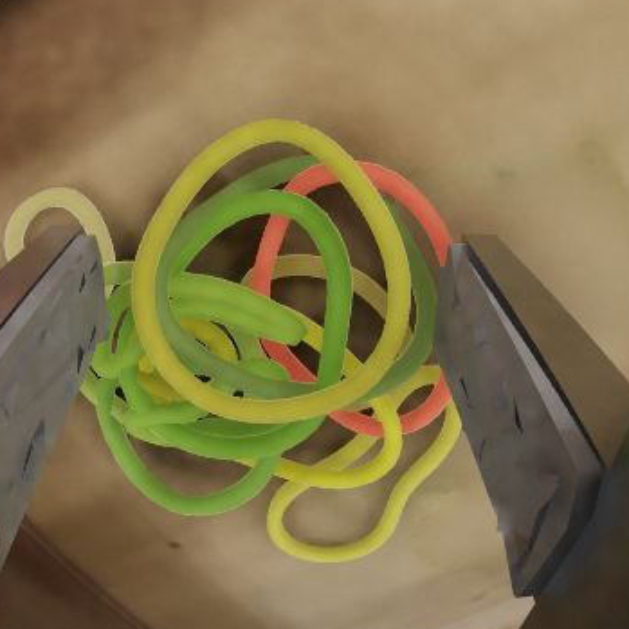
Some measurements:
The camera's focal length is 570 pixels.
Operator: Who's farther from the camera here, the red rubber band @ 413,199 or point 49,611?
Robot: I think point 49,611.
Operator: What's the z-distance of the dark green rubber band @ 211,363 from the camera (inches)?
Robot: About 3.0 inches.
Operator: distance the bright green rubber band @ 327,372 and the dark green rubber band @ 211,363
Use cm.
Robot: That's roughly 1.6 centimetres.
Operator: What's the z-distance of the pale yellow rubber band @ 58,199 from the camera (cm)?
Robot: Maybe 7.3 centimetres.
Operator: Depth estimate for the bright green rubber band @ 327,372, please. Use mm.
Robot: About 71 millimetres from the camera.
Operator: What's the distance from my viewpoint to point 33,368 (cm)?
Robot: About 4.7 centimetres from the camera.
